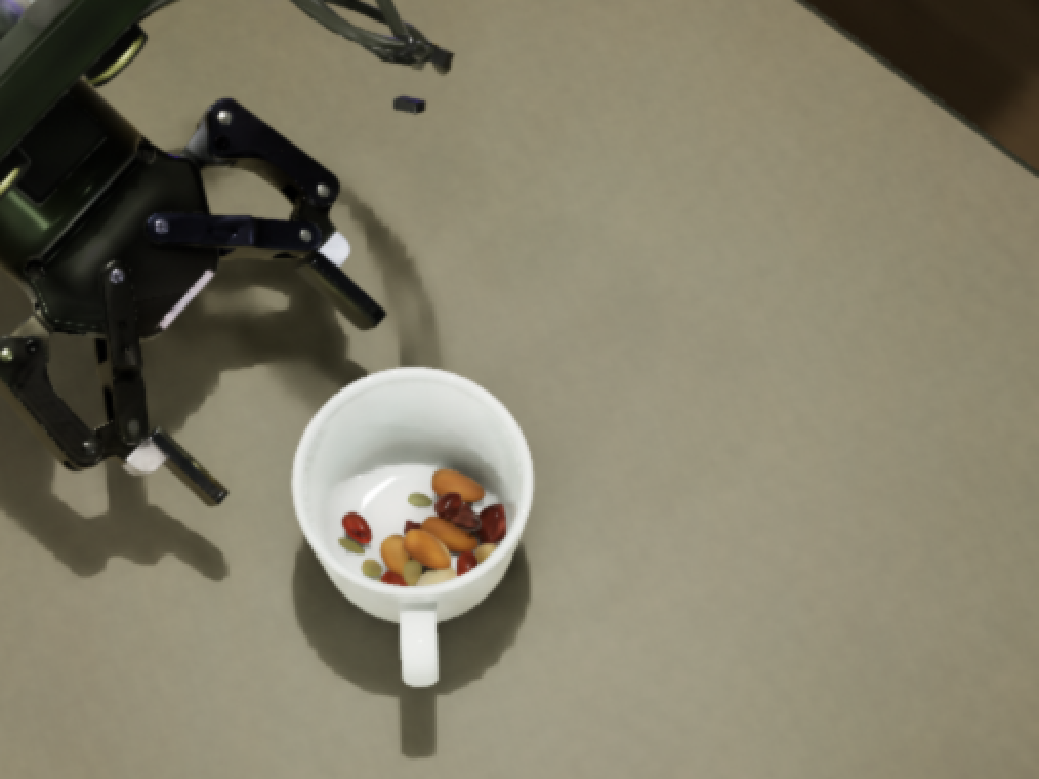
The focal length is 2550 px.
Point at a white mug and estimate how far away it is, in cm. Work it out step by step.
Pixel: (359, 437)
Endpoints: (344, 389), (489, 593)
Span in pixels = sqrt((489 - 344)**2 + (593 - 389)**2) = 250 px
True span ~ 9.5 cm
Distance from the camera = focal length * true span / span in pixels = 2550 * 9.5 / 250 = 96.9 cm
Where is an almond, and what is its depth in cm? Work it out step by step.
Pixel: (423, 552)
Endpoints: (404, 538), (450, 561)
Span in pixels = sqrt((450 - 404)**2 + (561 - 538)**2) = 51 px
True span ~ 2.1 cm
Distance from the camera = focal length * true span / span in pixels = 2550 * 2.1 / 51 = 105.0 cm
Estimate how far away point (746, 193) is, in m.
1.066
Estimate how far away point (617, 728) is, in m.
0.994
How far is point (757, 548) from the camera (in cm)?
101.6
